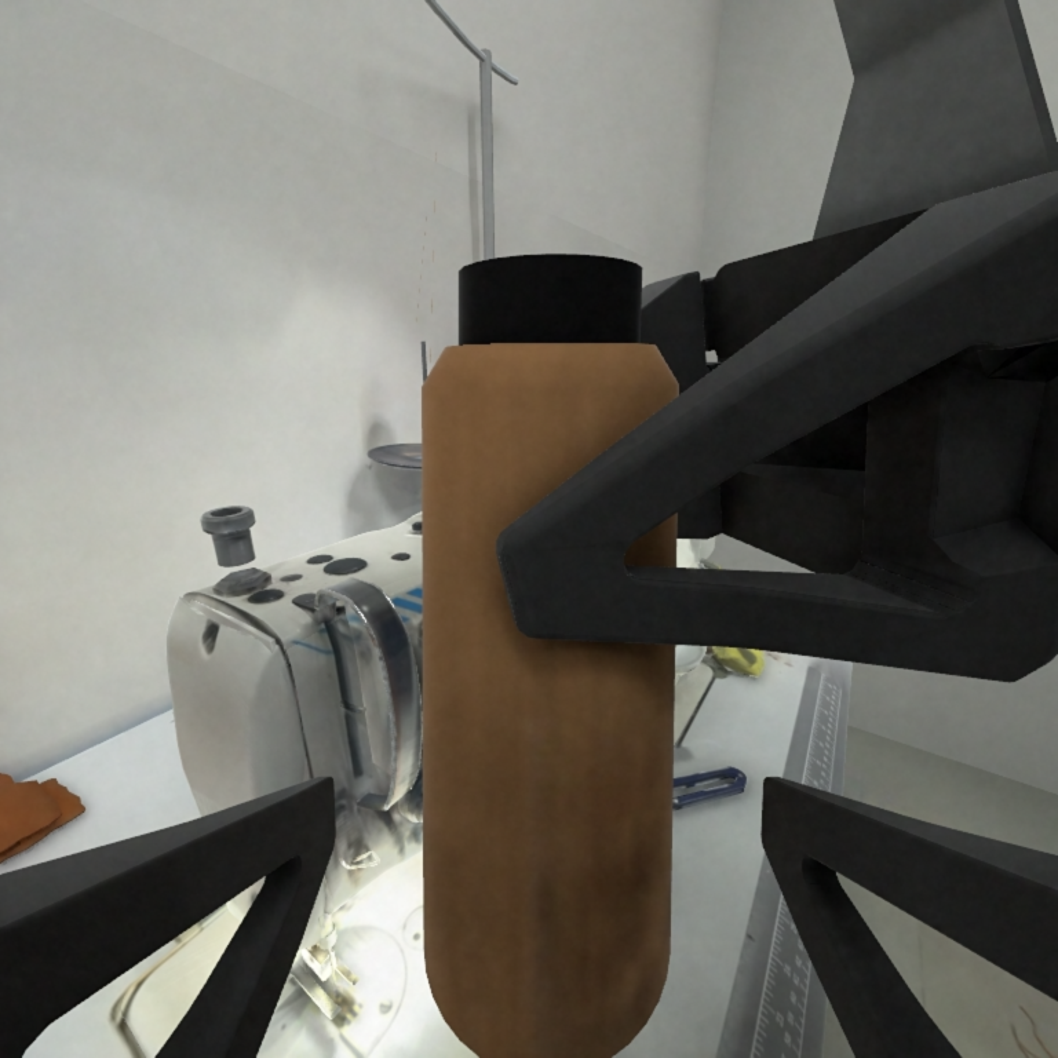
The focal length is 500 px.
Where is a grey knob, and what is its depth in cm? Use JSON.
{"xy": [233, 526], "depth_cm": 18.0}
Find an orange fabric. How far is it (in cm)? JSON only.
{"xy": [65, 799], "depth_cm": 35.5}
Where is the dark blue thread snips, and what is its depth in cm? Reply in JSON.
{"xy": [714, 774], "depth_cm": 37.7}
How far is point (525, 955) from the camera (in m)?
0.09
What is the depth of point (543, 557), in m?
0.06
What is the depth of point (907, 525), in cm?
7.4
